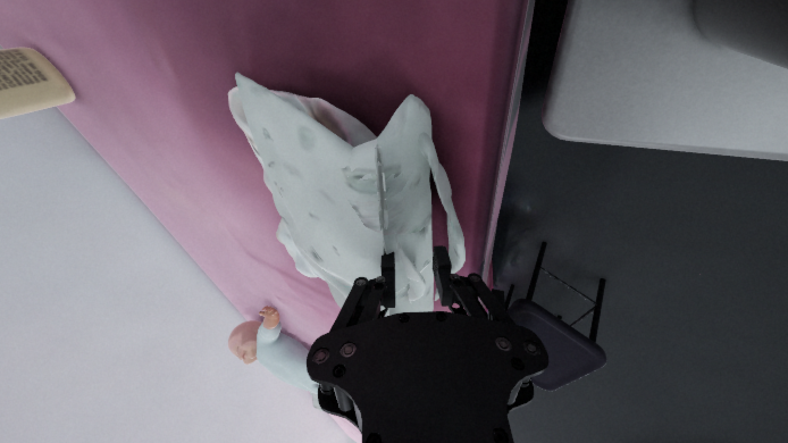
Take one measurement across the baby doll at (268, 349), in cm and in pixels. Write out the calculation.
True span ≈ 25.3 cm
Edge pixels: (246, 321), (298, 388)
Span in the image = √((298 - 246)² + (388 - 321)²) = 85 px
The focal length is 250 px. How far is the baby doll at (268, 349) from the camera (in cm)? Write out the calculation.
Distance = focal length × true span / span in the image = 250 × 25.3 / 85 = 74.4 cm
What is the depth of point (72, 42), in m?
0.295
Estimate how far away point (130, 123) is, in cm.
36.0
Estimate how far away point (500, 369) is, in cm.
9.0
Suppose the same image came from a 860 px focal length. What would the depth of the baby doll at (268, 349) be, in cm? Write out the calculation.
Distance = focal length × true span / span in the image = 860 × 25.3 / 85 = 256.0 cm
